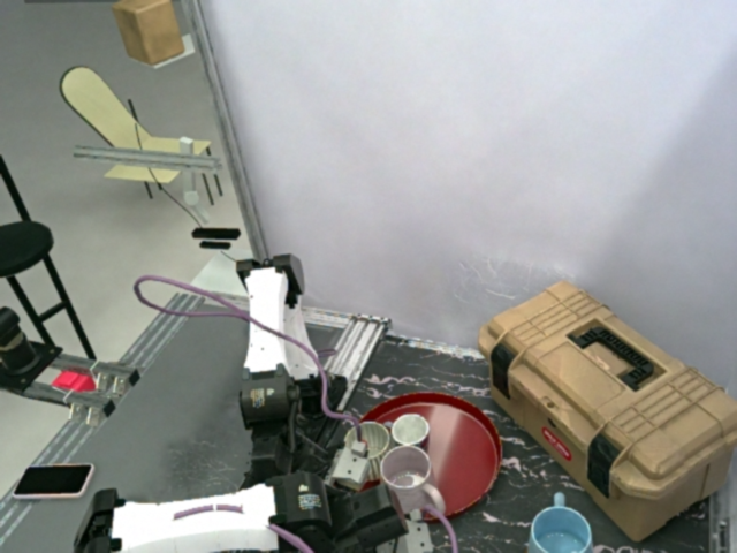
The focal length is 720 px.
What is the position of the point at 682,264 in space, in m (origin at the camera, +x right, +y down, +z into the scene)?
(0.580, -0.022, 1.321)

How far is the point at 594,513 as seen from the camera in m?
1.25

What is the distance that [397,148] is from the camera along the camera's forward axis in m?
1.41

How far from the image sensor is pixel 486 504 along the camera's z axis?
1290 millimetres

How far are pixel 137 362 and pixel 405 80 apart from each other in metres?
0.94

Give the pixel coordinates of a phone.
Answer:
(38,479)

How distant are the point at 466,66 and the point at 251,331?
0.59m

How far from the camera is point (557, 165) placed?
1.30 metres

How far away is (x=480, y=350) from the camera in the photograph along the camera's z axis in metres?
1.35

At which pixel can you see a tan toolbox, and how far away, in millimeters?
[541,369], 1249 millimeters

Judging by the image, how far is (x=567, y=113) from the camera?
1233 millimetres

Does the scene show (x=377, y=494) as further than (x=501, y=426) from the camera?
No

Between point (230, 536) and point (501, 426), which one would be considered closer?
point (230, 536)

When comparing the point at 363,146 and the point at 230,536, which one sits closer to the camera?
the point at 230,536

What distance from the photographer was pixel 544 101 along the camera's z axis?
123.7 cm

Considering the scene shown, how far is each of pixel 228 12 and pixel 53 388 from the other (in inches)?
36.84

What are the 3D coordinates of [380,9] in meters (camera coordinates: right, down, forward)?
(0.021, -0.465, 1.247)

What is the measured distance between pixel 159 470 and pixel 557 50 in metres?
1.09

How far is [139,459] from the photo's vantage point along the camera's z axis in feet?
4.85

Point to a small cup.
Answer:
(405, 430)
